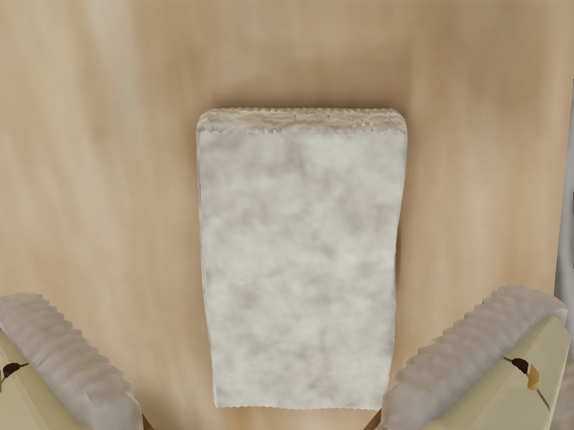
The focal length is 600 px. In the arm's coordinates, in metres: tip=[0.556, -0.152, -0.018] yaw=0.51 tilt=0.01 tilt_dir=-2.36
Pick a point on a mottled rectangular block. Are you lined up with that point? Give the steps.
Mottled rectangular block: at (332, 198)
Spot straight below the gripper: (274, 274)
Offset right in the image ≈ 0.018 m
Offset up in the image ≈ 0.026 m
Image right, in the arm's axes = (cos(yaw), sin(yaw)) = (cos(0.51), sin(0.51)) = (0.873, 0.488)
Image up, in the arm's axes = (-sin(yaw), cos(yaw)) = (-0.488, 0.873)
Move = offset right × image right + offset up × image up = 0.018 × (0.873, 0.488) + 0.026 × (-0.488, 0.873) = (0.003, 0.031) m
Target = tip + move = (0.556, -0.152) + (0.003, 0.031) = (0.559, -0.121) m
Length of the move = √(0.003² + 0.031²) = 0.031 m
Lined up (within 0.02 m)? 0.031 ≥ 0.02, so no
